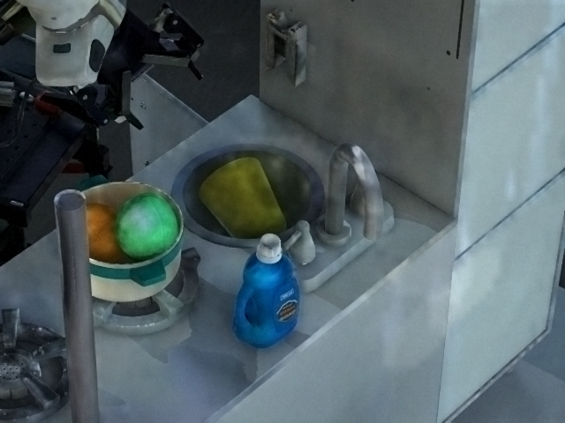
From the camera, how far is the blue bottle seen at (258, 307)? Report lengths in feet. 6.1 feet.
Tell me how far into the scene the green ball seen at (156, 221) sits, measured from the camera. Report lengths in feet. 6.1 feet.
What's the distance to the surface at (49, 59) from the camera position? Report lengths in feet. 6.3 feet.
